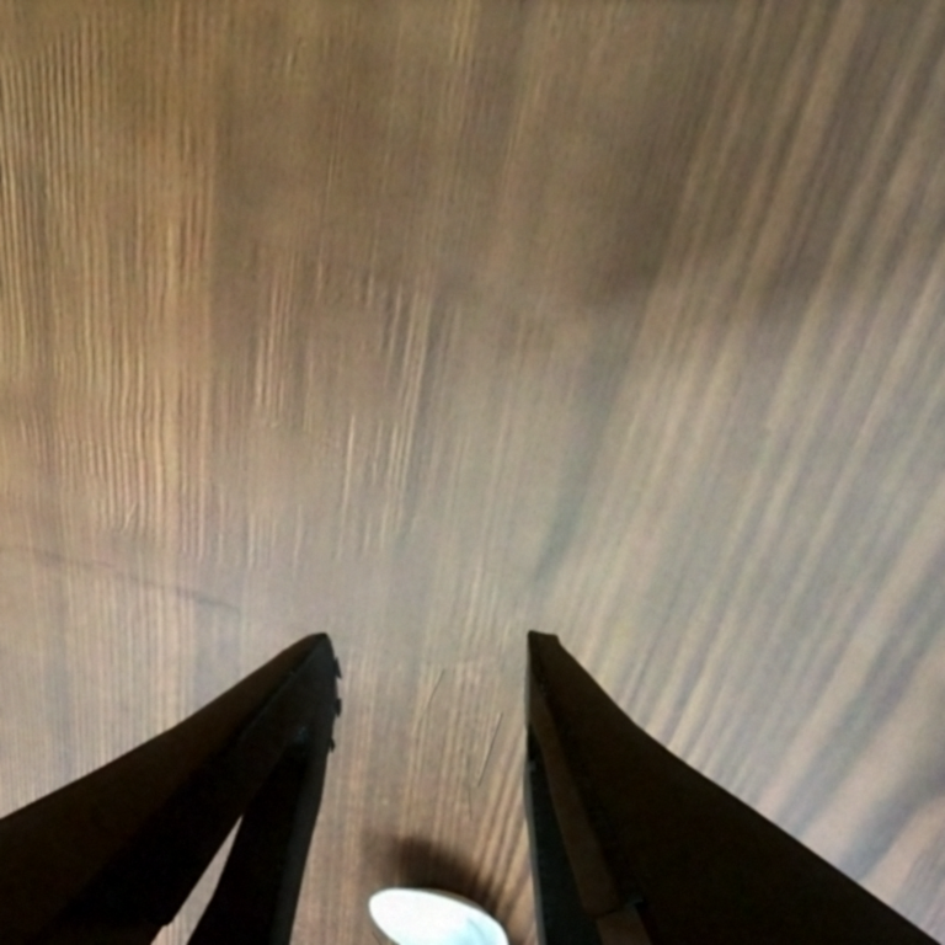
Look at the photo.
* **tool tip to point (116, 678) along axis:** 10.0cm.
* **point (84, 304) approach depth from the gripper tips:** 10.9cm.
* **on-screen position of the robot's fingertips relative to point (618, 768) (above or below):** Above.
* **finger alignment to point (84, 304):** Left by 11.1cm and up by 4.4cm.
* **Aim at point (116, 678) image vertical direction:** Down.
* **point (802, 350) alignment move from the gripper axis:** Right by 9.7cm and up by 3.5cm.
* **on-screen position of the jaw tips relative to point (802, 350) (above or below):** Below.
